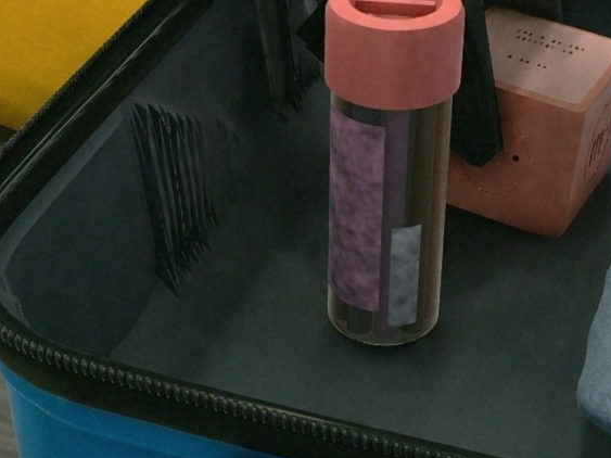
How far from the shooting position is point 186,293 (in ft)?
1.691

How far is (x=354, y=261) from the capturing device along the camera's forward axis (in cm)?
50.0

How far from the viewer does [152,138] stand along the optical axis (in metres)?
0.496

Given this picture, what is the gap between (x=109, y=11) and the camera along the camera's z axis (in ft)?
2.359

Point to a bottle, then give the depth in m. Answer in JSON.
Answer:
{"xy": [394, 294], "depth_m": 0.503}

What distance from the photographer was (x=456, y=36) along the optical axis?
1.508 ft

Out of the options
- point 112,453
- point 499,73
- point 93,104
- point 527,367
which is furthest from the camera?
point 499,73

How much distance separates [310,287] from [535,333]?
8.4 centimetres

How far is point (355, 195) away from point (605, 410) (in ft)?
0.358

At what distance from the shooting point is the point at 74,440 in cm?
38.4

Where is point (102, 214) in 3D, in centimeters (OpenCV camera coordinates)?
(-6.4, -0.5, 46.9)

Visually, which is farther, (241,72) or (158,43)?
(241,72)

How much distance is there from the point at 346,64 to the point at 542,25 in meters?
0.156

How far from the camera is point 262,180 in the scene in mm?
578

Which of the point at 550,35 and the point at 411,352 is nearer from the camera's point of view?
the point at 411,352

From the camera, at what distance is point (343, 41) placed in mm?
458

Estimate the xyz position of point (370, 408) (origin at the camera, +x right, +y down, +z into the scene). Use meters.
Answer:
(0.021, 0.059, 0.485)

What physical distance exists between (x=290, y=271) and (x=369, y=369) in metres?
0.061
